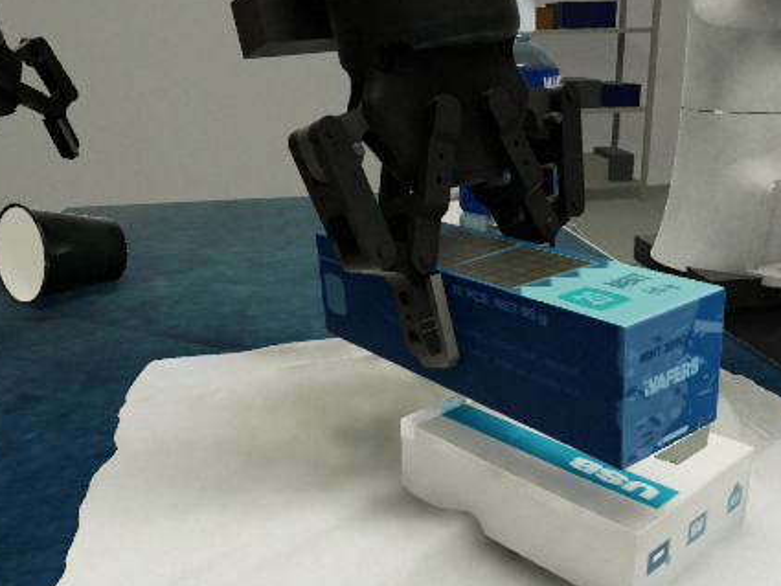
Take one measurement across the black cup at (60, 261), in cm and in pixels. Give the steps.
Real size ≈ 7.2 cm
Endpoints: (60, 213), (60, 293)
Size in the image = 293 - 213 = 80 px
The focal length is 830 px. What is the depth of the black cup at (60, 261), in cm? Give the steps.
Distance from the camera = focal length × real size / size in the image = 830 × 7.2 / 80 = 74.7 cm
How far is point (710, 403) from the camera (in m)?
0.30
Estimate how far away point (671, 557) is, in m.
0.34
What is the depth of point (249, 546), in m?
0.37
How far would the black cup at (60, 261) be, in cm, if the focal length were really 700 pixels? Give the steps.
Distance from the camera = focal length × real size / size in the image = 700 × 7.2 / 80 = 63.0 cm
